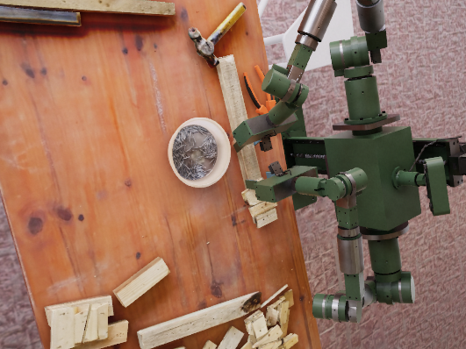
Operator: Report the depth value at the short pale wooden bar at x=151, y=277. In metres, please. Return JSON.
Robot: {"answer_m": 1.26}
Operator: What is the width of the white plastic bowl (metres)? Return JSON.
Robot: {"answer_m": 0.17}
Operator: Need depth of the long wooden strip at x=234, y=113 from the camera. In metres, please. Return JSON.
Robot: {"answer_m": 1.39}
